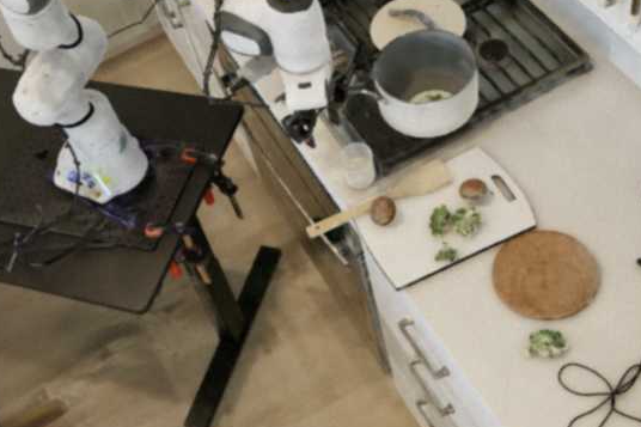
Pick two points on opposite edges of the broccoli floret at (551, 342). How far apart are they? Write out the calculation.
True size ≈ 5.7 cm
Endpoints: (532, 342), (567, 342)
Size in pixels = 567 - 532 = 35 px
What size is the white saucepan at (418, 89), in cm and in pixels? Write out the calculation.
True size ≈ 22.1 cm
Endpoints: (391, 126), (459, 36)
Size in pixels = √((459 - 391)² + (126 - 36)²) = 113 px
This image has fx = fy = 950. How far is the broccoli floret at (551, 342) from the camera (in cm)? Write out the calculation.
Depth = focal length × true size / size in pixels = 950 × 5.7 / 35 = 154.7 cm
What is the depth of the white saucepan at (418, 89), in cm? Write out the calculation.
Depth = focal length × true size / size in pixels = 950 × 22.1 / 113 = 185.8 cm
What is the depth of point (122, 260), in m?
2.094
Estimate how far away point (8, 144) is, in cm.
237.6
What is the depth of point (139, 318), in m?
2.936
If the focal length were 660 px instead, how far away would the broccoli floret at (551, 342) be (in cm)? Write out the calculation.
Depth = focal length × true size / size in pixels = 660 × 5.7 / 35 = 107.5 cm
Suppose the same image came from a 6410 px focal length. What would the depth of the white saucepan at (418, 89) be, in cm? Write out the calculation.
Depth = focal length × true size / size in pixels = 6410 × 22.1 / 113 = 1253.6 cm
